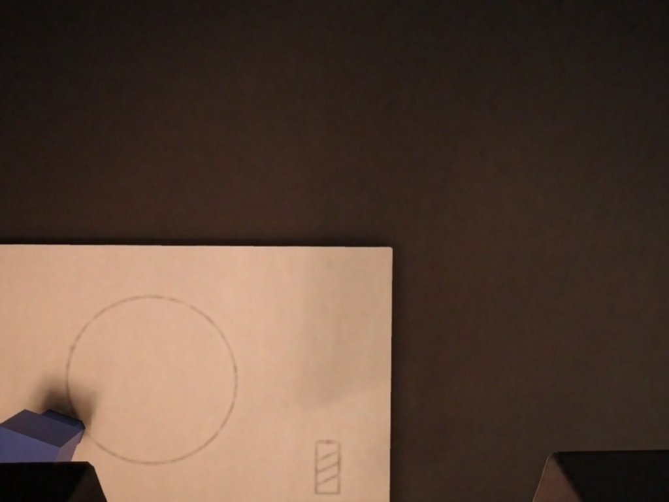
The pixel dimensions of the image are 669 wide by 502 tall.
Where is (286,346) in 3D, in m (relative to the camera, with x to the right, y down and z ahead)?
(-0.018, 0.035, 0.201)

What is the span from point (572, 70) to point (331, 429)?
0.161 meters

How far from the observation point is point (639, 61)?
0.672 feet

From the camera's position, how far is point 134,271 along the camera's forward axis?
199mm

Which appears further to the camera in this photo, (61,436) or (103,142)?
(103,142)

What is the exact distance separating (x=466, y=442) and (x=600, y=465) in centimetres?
17.5

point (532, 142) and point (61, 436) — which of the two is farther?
point (532, 142)

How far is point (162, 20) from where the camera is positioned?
0.660 feet

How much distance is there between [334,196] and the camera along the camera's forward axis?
20.5 cm

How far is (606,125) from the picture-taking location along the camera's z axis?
0.675ft

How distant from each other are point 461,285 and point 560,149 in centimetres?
6.3

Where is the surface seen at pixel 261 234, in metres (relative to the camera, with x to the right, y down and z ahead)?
(-0.028, -0.006, 0.205)

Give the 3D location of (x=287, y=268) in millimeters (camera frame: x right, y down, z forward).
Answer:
(-17, 7, 200)

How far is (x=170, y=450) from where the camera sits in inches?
7.94

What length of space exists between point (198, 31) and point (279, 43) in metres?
0.030

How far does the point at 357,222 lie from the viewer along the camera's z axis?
0.206 metres

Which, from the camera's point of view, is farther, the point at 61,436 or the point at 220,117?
the point at 220,117

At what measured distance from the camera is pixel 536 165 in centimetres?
20.6

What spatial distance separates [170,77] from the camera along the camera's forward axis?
0.202 metres

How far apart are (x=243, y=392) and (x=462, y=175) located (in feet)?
0.378

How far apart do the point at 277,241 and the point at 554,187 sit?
0.107 metres
